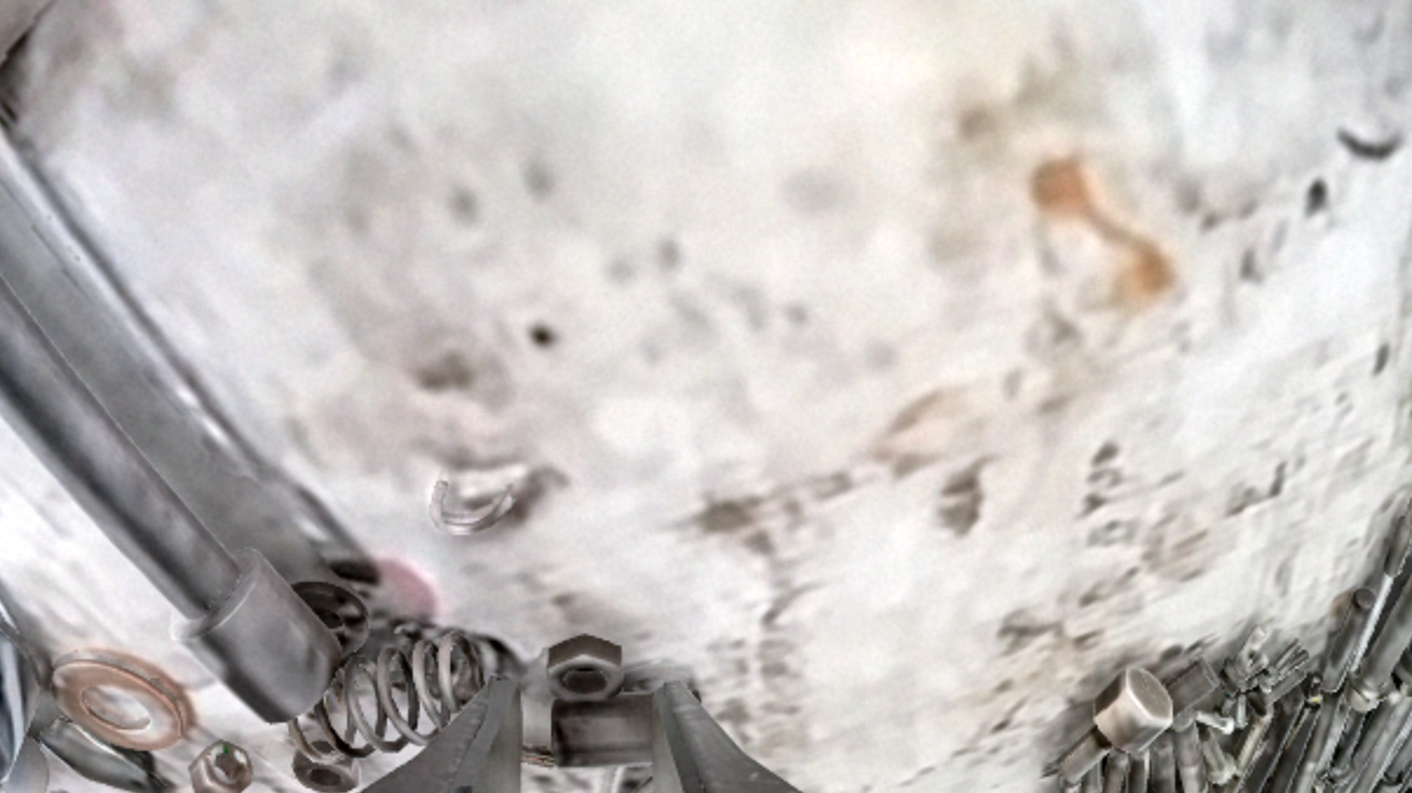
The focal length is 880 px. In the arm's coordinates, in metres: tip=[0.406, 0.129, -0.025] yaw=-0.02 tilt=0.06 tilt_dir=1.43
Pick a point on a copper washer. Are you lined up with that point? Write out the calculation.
Copper washer: pixel (158, 702)
Where the gripper would land: (581, 614)
Gap right in the picture ≈ -0.087 m
Gap up in the picture ≈ -0.027 m
Picture right, in the arm's axes = (cos(yaw), sin(yaw)) = (cos(-0.02), sin(-0.02)) = (1.000, -0.020)
Picture up, in the arm's axes = (-sin(yaw), cos(yaw)) = (0.020, 1.000)
Move = gap right × picture right + gap up × picture up = -0.087 × (1.000, -0.020) + (-0.027) × (0.020, 1.000) = (-0.088, -0.025) m
New position = tip + move = (0.406, 0.129) + (-0.088, -0.025) = (0.318, 0.104) m
Length of the move = √((-0.088)² + (-0.025)²) = 0.091 m
Lined up (within 0.02 m)? 0.091 ≥ 0.02, so no
